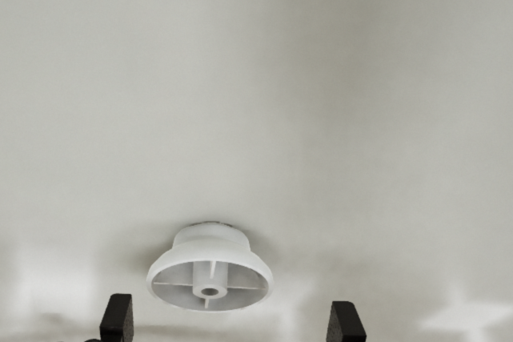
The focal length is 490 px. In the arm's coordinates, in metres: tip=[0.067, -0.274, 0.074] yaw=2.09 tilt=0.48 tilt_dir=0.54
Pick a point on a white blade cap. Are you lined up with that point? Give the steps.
White blade cap: at (220, 275)
Where the gripper would land: (230, 249)
Offset right in the image ≈ -0.004 m
Offset up in the image ≈ -0.008 m
Image right, in the arm's axes = (cos(yaw), sin(yaw)) = (cos(2.09), sin(2.09)) = (-0.496, 0.868)
Image up, in the arm's axes = (-sin(yaw), cos(yaw)) = (-0.868, -0.496)
Move = offset right · image right + offset up · image up = -0.004 · (-0.496, 0.868) + (-0.008) · (-0.868, -0.496) = (0.009, 0.000) m
Target = tip + move = (0.067, -0.274) + (0.009, 0.000) = (0.076, -0.274) m
Distance to move = √(0.009² + 0.000²) = 0.009 m
Lined up (within 0.02 m)? 0.009 < 0.02, so yes
